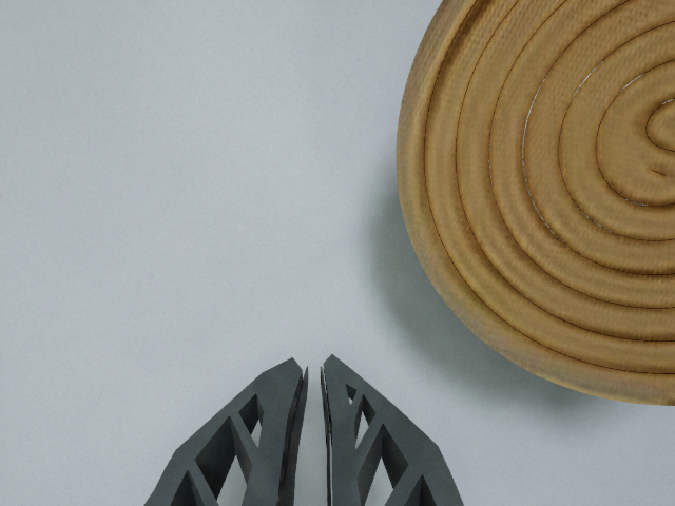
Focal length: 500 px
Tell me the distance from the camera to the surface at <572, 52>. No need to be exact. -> 0.11 m.
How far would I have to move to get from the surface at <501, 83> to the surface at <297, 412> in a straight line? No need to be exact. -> 0.09 m.
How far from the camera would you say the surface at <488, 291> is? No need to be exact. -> 0.12 m.
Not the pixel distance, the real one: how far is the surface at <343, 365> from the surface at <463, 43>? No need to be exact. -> 0.08 m.
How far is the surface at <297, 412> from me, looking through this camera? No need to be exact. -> 0.11 m.
